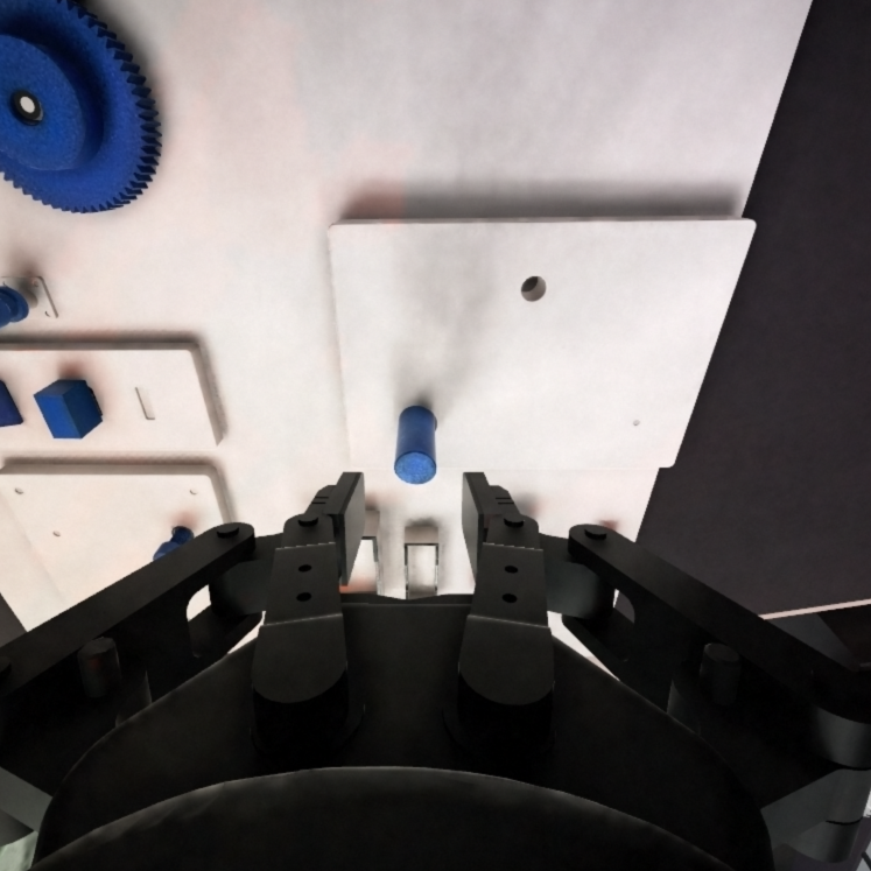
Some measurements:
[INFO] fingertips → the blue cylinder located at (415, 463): 1.9 centimeters
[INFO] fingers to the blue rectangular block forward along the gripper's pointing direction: 3.8 centimeters
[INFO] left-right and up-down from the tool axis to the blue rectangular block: Left 14.8 centimeters and up 2.4 centimeters
